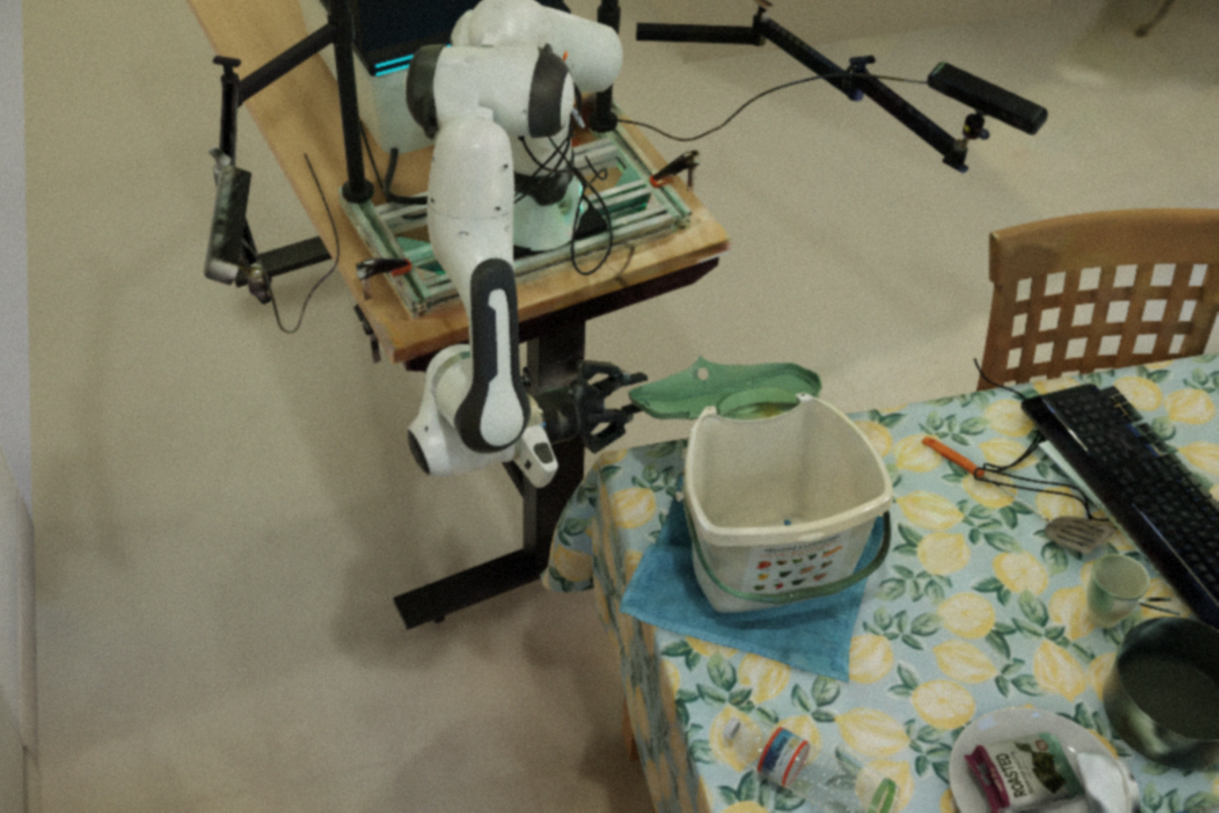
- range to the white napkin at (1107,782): 6.3 feet
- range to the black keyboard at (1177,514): 7.2 feet
